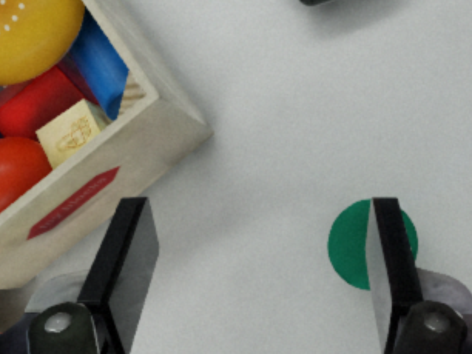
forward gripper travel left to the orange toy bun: 0.103 metres
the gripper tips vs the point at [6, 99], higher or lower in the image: lower
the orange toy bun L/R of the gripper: left
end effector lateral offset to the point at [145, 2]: 0.072 metres to the left
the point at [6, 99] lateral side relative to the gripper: left
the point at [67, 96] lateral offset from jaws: 0.098 metres to the left
